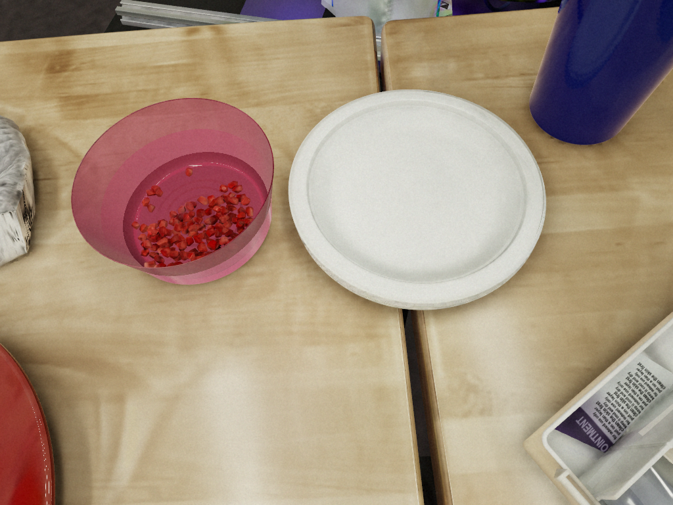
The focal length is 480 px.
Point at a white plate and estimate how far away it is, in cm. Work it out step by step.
Pixel: (415, 216)
Edge pixels: (289, 199), (546, 199)
Size in the image = 546 - 289 = 257 px
Real size ~ 15.2 cm
Depth = focal length * real size / size in the image = 480 * 15.2 / 257 = 28.4 cm
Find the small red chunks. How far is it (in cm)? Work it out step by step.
Pixel: (163, 248)
Edge pixels: (143, 248), (252, 207)
Size in the image = sqrt((252 - 143)**2 + (248 - 207)**2) = 116 px
Real size ~ 7.2 cm
Depth = focal length * real size / size in the image = 480 * 7.2 / 116 = 29.8 cm
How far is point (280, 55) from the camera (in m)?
0.378
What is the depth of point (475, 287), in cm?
25.7
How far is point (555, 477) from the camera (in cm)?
20.2
